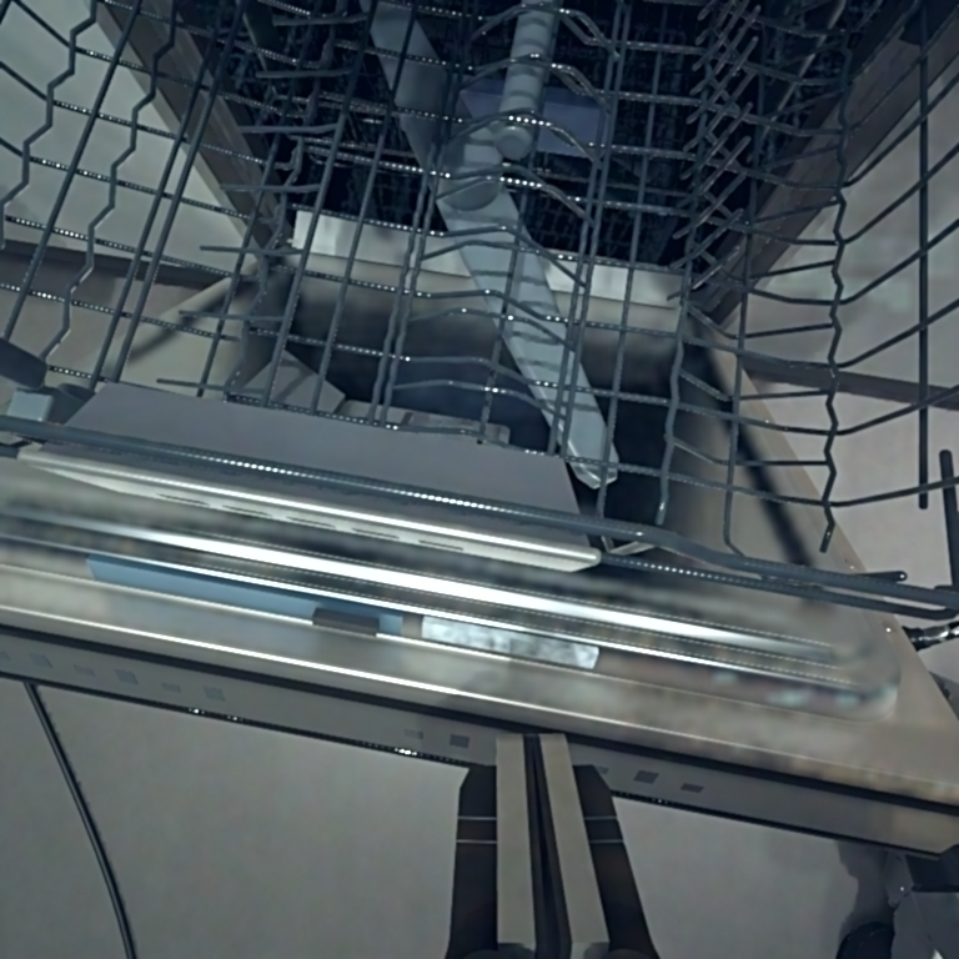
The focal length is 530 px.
> Of pixel x=69, y=495 and pixel x=526, y=543, which is nearer to your fingertips?
Options: pixel x=526, y=543 | pixel x=69, y=495
pixel x=526, y=543
> In the gripper frame, how far must I translate up or down so I'm aligned with pixel x=528, y=146?
Options: 16 cm up | 16 cm down
16 cm up
> how far till the fingertips are even with pixel x=528, y=146
Options: 29 cm | 46 cm | 12 cm | 18 cm
29 cm
